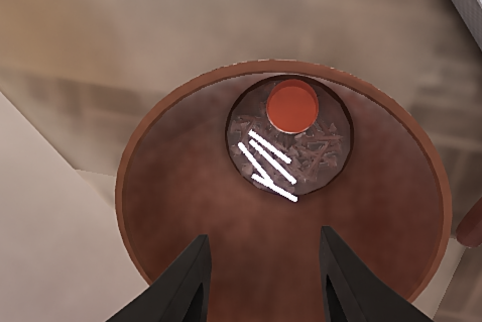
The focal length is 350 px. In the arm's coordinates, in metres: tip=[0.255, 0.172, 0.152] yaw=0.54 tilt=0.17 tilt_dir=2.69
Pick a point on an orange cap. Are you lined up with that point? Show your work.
Orange cap: at (283, 107)
Where the gripper would land: (283, 134)
Error right in the picture ≈ 0.001 m
Error up in the picture ≈ 0.021 m
Picture right, in the arm's axes = (cos(yaw), sin(yaw)) = (cos(0.54), sin(0.54)) = (0.858, 0.514)
Picture up, in the arm's axes = (-sin(yaw), cos(yaw)) = (-0.514, 0.858)
Move = error right × picture right + error up × picture up = 0.001 × (0.858, 0.514) + 0.021 × (-0.514, 0.858) = (-0.010, 0.019) m
New position = tip + move = (0.255, 0.172) + (-0.010, 0.019) = (0.245, 0.191) m
Distance to move = √((-0.010)² + 0.019²) = 0.021 m
Lined up (within 0.02 m)? 0.021 ≥ 0.02, so no
